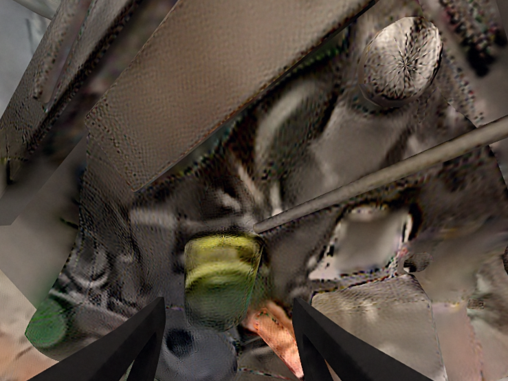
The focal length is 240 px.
Prompt: I'd like the real length of the green yellow cylinder, please. In cm, please. A rough figure will do.
Response: Probably 5 centimetres.

Prompt: Judging from the image, how far is the rod located at (470, 143) from the brown block located at (261, 5) (cm)? A rough figure will do.
Response: The distance is about 7 centimetres.

Prompt: Please work out how wide the green yellow cylinder is. In cm, please. A rough figure will do.
Response: 3 centimetres

Prompt: How far into the scene is the brown block, counting from the camera (cm)? A rough figure will do.
Response: Looks like 7 centimetres.

